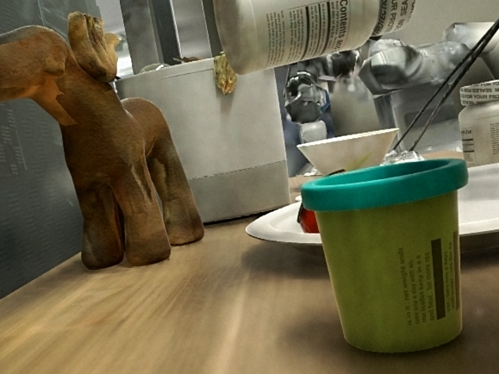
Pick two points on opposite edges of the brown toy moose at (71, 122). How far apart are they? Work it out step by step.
Real size ≈ 16.9 cm
Edge pixels: (17, 28), (154, 264)
Apparent size = sqrt((154 - 17)^2 + (264 - 28)^2) = 273 px
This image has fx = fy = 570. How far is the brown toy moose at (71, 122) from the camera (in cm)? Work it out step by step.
Depth = focal length * real size / apparent size = 570 * 16.9 / 273 = 35.3 cm
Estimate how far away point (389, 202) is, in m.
0.159
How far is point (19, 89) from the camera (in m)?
0.324
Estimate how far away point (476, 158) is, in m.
0.471
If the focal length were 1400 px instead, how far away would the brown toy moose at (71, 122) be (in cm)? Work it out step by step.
Depth = focal length * real size / apparent size = 1400 * 16.9 / 273 = 86.7 cm
